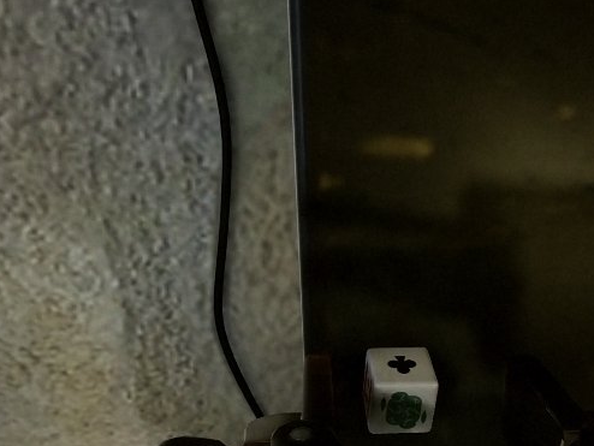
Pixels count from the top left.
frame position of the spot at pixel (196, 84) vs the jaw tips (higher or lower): higher
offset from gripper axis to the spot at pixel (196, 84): 114mm left / 73mm up
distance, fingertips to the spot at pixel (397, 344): 12mm
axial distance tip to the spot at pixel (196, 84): 403mm
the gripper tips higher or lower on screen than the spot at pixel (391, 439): higher
